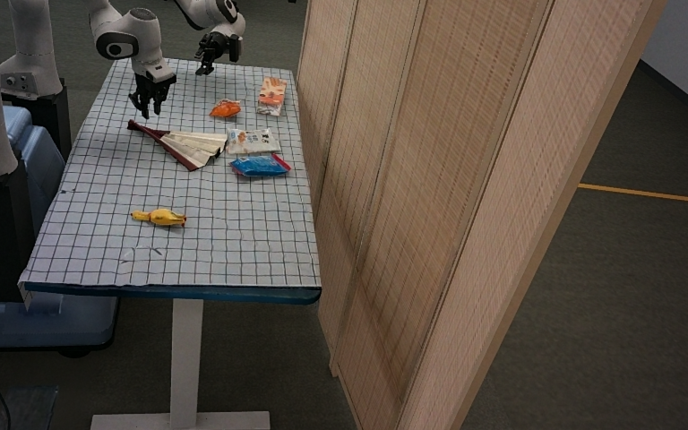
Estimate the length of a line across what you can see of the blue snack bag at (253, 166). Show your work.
Real size ≈ 17.2 cm
Opposite edges: (233, 168), (286, 163)
Apparent size = √((286 − 233)² + (168 − 163)²) = 53 px
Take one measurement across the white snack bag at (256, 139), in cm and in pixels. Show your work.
Real size ≈ 16.6 cm
Opposite edges: (226, 141), (276, 139)
Apparent size = √((276 − 226)² + (141 − 139)²) = 50 px
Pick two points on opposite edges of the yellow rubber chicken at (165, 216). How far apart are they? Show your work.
Real size ≈ 14.7 cm
Opposite edges: (130, 214), (186, 218)
Apparent size = √((186 − 130)² + (218 − 214)²) = 56 px
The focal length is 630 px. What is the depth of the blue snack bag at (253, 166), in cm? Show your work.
Distance from the camera = focal length × real size / apparent size = 630 × 17.2 / 53 = 204.5 cm
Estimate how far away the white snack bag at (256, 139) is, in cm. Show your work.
Distance from the camera = focal length × real size / apparent size = 630 × 16.6 / 50 = 209.2 cm
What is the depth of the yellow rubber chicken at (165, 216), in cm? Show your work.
Distance from the camera = focal length × real size / apparent size = 630 × 14.7 / 56 = 165.4 cm
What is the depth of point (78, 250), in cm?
155.0
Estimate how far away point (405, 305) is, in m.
1.754
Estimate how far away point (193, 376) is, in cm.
187.9
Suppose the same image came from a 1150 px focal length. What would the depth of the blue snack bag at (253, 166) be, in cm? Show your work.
Distance from the camera = focal length × real size / apparent size = 1150 × 17.2 / 53 = 373.2 cm
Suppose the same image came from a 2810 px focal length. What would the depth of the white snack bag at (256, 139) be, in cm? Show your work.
Distance from the camera = focal length × real size / apparent size = 2810 × 16.6 / 50 = 932.9 cm
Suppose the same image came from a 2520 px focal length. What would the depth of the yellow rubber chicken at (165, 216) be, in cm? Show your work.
Distance from the camera = focal length × real size / apparent size = 2520 × 14.7 / 56 = 661.5 cm
